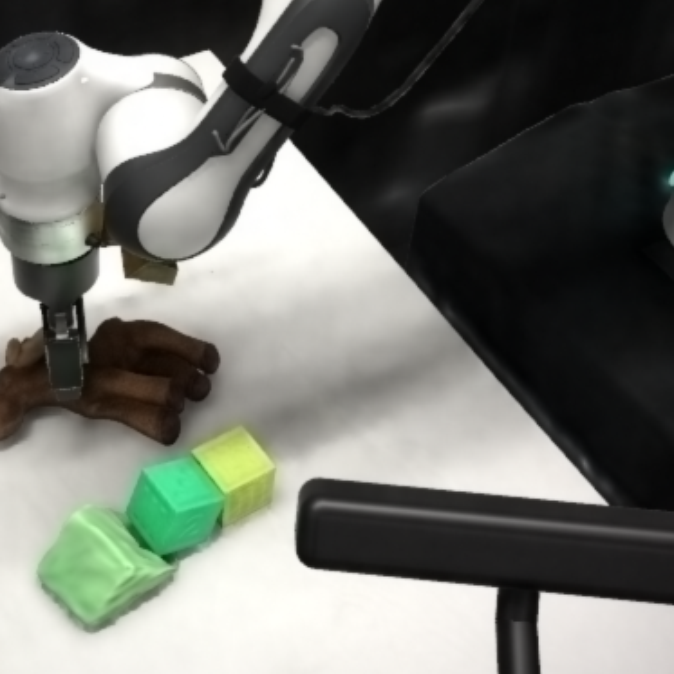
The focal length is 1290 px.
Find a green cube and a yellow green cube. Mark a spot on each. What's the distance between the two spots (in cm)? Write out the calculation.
Green cube: at (179, 488), depth ≈ 109.4 cm
Yellow green cube: at (246, 477), depth ≈ 111.3 cm
Offset across the image ≈ 5.8 cm
Depth offset = 111.3 - 109.4 = 1.9 cm
Total distance = sqrt(offset across the image^2 + depth offset^2) = sqrt(5.8^2 + 1.9^2) = 6.1 cm
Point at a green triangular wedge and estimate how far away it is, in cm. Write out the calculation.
Pixel: (96, 550)
Opposite edges: (64, 522), (136, 597)
Size in the image = sqrt((136 - 64)^2 + (597 - 522)^2) = 104 px
Physical size ≈ 8.7 cm
Distance from the camera = focal length * physical size / size in the image = 1290 * 8.7 / 104 = 107.9 cm
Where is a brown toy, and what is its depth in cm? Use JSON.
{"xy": [129, 365], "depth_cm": 124.2}
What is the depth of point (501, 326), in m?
1.32
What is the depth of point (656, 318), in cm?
125.2
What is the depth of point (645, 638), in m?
1.06
